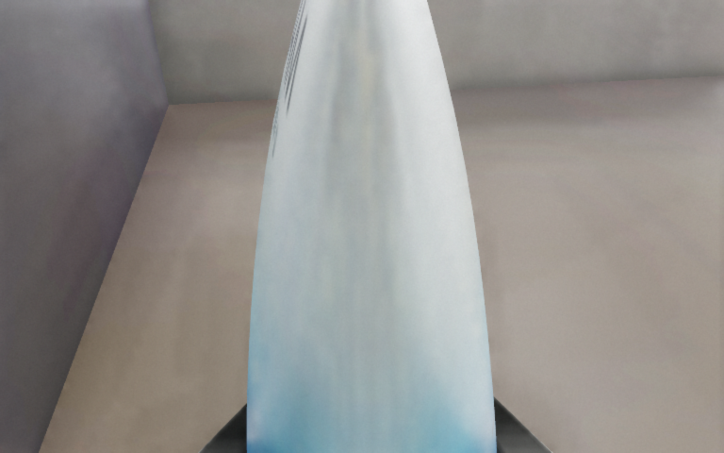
Next, the distance between the spot at (636, 396) and the spot at (234, 393). Use cm. Just the number.
10.7
Next, the distance between the spot at (501, 251) and the spot at (547, 244). Use cm. Just the number.
1.6
Next, the distance between the spot at (496, 302) and the spot at (193, 437). Use cm. Just the number.
9.8
How much farther away does the spot at (547, 244) sit than the spot at (636, 396) in cm? Just the number.
5.6
